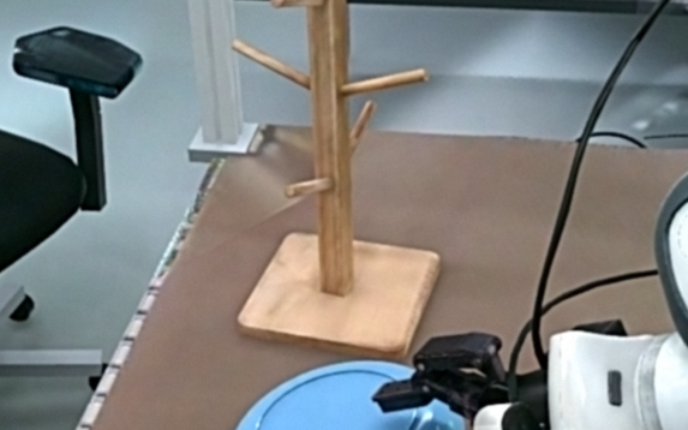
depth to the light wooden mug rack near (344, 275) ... 1.09 metres
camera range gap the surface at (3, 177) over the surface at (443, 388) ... 1.08 metres
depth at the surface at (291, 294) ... 1.11 metres
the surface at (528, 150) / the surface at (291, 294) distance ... 0.38 metres
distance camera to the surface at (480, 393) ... 0.80 metres
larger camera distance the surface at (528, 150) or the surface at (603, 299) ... the surface at (528, 150)
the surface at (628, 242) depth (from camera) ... 1.19 metres
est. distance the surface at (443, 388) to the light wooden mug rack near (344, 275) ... 0.30 metres
